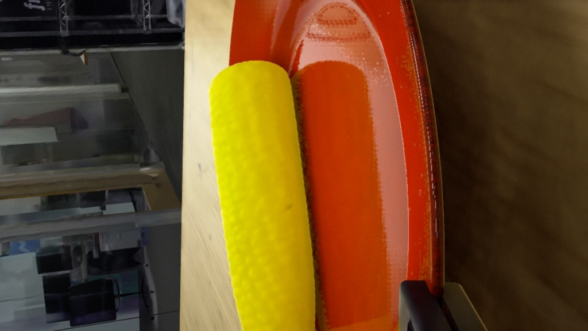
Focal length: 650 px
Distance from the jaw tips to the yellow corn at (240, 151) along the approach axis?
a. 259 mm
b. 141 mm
b
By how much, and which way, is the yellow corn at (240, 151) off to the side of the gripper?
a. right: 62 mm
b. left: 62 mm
b
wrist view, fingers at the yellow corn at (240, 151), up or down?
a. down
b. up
b
